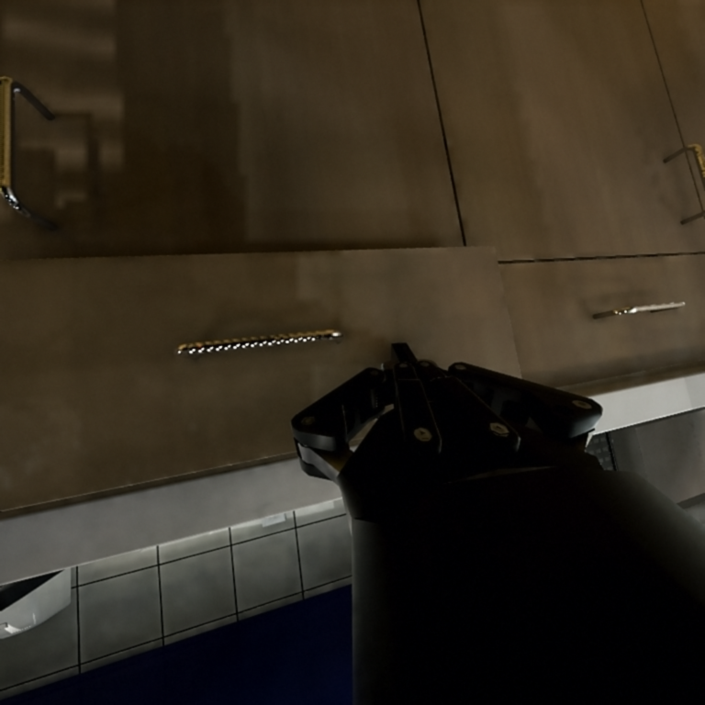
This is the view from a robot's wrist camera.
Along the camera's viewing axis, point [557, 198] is 27.8cm out.
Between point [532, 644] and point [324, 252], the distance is 19.3cm.
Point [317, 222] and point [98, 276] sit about 17.4cm from each other.
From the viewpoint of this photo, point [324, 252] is 17.3cm away.
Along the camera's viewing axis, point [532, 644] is 2.4cm out.
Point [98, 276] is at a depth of 14.3cm.
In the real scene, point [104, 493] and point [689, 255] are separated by 72.8cm, point to point.
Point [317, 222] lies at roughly 21.5cm from the camera.
